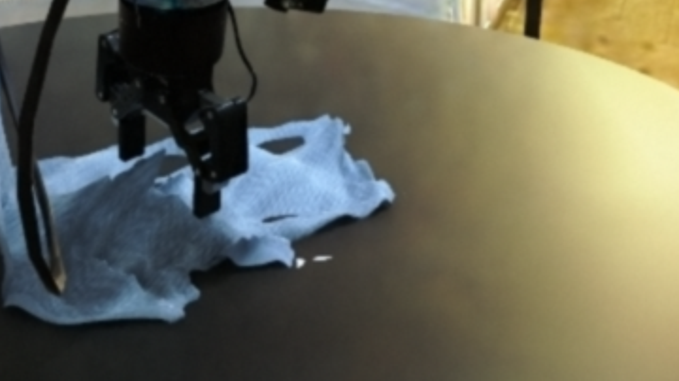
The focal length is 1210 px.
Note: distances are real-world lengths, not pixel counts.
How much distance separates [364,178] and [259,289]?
0.597 ft

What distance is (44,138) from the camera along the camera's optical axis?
1.117m

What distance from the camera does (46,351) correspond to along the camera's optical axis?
2.614ft

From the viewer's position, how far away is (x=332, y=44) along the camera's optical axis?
132.7 cm

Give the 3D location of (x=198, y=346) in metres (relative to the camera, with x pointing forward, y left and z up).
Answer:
(0.797, 0.092, -0.102)

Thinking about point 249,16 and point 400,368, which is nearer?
point 400,368

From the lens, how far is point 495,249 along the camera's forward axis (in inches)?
35.38

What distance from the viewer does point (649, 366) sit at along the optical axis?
29.86 inches

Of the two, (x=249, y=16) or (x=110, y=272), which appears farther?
(x=249, y=16)

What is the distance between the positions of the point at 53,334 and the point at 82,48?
59.7 centimetres

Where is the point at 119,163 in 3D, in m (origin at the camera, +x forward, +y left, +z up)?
(1.047, 0.190, 0.024)

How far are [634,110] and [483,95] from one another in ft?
0.473

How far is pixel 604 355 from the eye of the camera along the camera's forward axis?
0.771 m

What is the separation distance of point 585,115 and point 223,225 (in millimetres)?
391

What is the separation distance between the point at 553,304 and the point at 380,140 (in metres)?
0.307

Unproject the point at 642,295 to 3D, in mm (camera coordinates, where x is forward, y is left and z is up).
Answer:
(835, -208, -72)

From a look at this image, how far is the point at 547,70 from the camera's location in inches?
48.45

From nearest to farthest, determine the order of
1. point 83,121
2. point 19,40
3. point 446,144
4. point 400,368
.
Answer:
point 400,368 < point 446,144 < point 83,121 < point 19,40

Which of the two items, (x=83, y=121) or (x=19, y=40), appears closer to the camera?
(x=83, y=121)

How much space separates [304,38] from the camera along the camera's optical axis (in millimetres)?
1348

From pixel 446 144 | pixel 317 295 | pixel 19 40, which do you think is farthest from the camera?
pixel 19 40

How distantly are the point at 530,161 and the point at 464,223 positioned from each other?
129 mm

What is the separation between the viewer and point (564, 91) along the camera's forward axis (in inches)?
46.37
